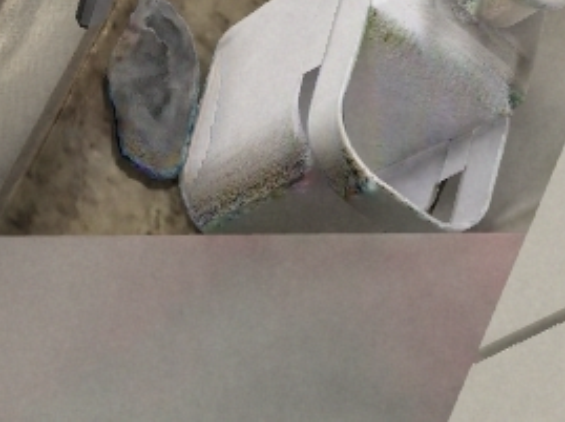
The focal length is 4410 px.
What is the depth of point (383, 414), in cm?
179.6
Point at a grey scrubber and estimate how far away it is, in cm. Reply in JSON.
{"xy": [148, 91], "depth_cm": 208.8}
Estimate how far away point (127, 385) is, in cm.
187.2
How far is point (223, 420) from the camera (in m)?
1.832
